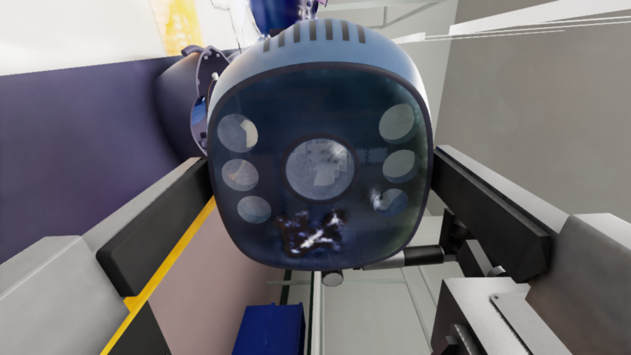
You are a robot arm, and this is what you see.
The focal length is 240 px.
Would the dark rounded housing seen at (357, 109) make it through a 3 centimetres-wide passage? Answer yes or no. No
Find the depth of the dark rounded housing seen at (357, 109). The image puts the dark rounded housing seen at (357, 109) at a depth of 6.3 centimetres.
